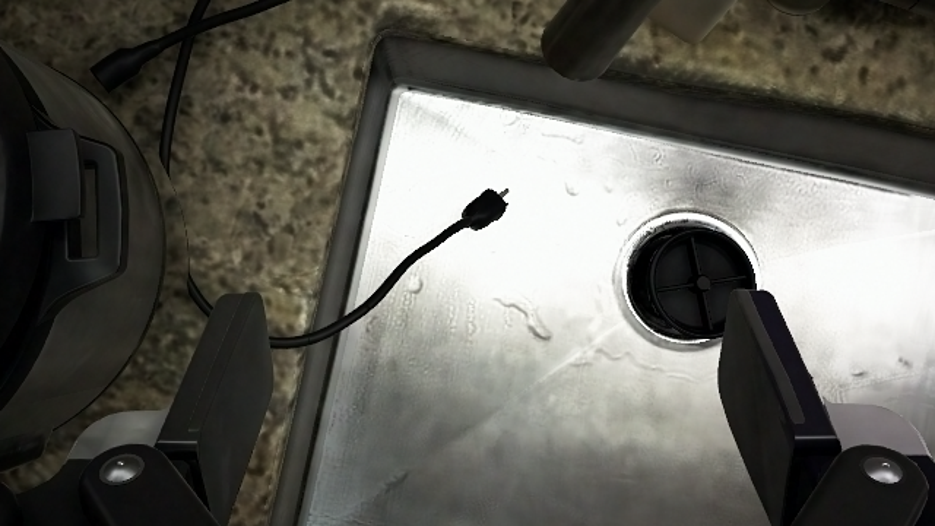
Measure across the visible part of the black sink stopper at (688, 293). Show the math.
True size ≈ 8.2 cm
Opposite edges: (667, 324), (728, 236)
Size in the image = √((728 - 667)² + (324 - 236)²) = 107 px
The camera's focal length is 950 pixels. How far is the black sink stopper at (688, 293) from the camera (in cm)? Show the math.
Depth = focal length × true size / size in the image = 950 × 8.2 / 107 = 72.8 cm
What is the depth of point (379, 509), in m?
0.73
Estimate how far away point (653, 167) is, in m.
0.75
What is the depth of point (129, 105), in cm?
59.6
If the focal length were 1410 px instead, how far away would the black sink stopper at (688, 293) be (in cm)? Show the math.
Depth = focal length × true size / size in the image = 1410 × 8.2 / 107 = 108.1 cm
